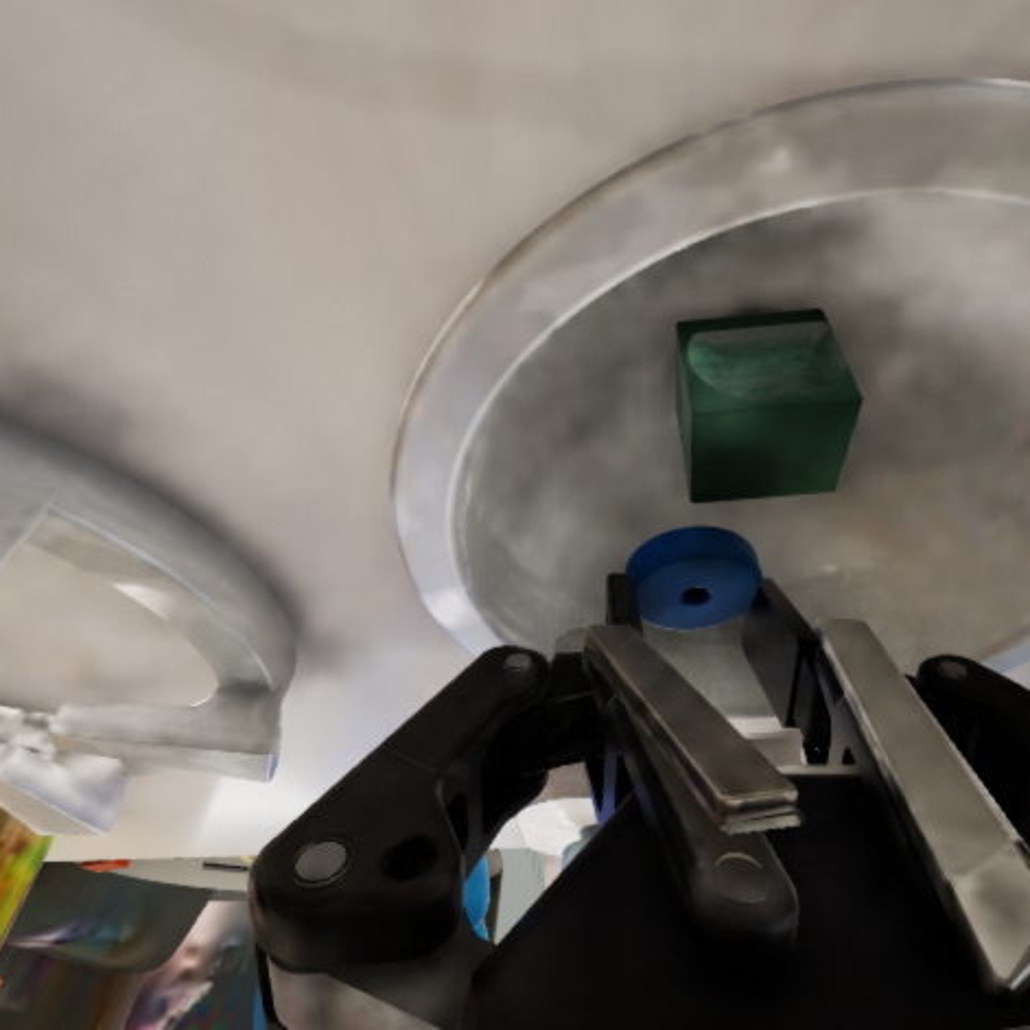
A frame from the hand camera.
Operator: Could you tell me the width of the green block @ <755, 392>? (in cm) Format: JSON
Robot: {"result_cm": 4.7}
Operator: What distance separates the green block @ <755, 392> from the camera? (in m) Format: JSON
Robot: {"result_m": 0.135}
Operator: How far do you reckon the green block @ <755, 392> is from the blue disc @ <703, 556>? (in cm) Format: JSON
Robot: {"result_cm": 4.0}
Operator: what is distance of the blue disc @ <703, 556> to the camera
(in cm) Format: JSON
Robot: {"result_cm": 14.6}
